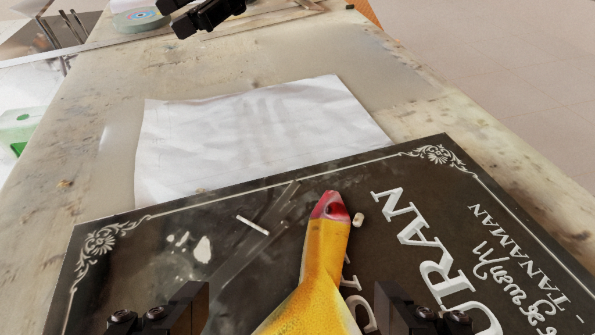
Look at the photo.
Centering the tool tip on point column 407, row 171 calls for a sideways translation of twelve centimetres to the right.
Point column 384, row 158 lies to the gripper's right.
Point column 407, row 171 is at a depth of thirty centimetres.
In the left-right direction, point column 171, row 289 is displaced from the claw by ten centimetres to the left.
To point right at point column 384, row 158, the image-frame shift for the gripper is up.
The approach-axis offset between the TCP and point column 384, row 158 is twenty centimetres.
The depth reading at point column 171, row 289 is twenty-two centimetres.
